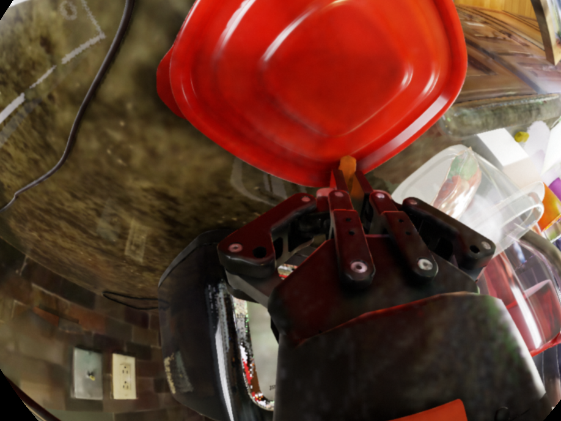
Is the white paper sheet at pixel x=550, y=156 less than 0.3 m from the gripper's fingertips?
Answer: No
